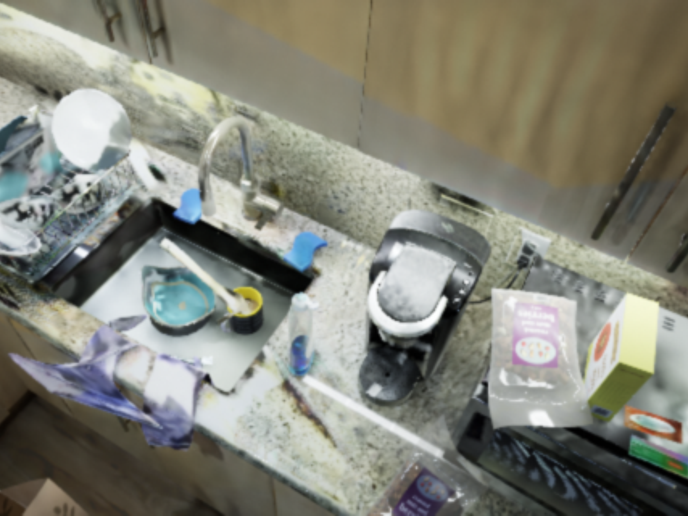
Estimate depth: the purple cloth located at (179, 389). Estimated at 128 cm.
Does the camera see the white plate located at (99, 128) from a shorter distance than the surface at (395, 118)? no
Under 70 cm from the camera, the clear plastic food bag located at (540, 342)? no
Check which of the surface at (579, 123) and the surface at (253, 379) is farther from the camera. It would be the surface at (253, 379).
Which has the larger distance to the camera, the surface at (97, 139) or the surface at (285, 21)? The surface at (97, 139) is further away.
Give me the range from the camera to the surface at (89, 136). Somewhere near 154 cm.
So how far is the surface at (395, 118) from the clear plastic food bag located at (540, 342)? They're about 44 cm apart.
